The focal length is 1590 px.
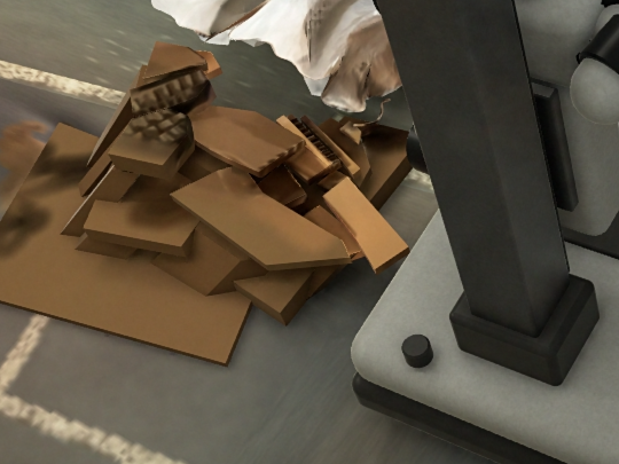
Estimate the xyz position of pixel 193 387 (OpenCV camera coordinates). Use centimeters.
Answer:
(-18.4, 24.6, 251.6)

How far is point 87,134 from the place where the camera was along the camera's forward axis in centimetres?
289.1

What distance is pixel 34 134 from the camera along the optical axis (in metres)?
2.943

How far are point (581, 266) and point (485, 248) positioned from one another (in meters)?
0.318

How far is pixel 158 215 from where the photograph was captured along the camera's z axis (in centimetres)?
262.6

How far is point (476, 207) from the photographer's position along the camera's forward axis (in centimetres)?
188.6

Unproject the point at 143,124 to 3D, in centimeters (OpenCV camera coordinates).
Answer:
(-27.2, -17.7, 261.0)

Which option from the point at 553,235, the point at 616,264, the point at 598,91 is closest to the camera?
the point at 598,91

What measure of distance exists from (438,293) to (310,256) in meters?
0.287

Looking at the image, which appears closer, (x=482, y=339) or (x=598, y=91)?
(x=598, y=91)

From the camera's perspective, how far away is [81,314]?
264.3 centimetres

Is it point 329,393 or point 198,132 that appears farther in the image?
point 198,132

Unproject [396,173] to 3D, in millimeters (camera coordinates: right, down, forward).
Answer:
(143, -97, 2634)

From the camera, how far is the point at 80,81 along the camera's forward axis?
299.7 centimetres

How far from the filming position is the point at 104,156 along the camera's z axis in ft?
9.032

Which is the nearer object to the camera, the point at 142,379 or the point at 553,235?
the point at 553,235

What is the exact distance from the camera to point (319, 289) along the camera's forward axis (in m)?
2.548

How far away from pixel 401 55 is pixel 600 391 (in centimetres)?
62.2

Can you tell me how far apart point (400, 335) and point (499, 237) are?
14.11 inches

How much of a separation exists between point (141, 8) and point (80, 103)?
9.73 inches

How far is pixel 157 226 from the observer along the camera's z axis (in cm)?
261.4

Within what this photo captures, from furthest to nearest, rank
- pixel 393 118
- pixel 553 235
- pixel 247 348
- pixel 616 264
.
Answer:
pixel 393 118
pixel 247 348
pixel 616 264
pixel 553 235

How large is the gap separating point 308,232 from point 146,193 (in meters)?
0.325
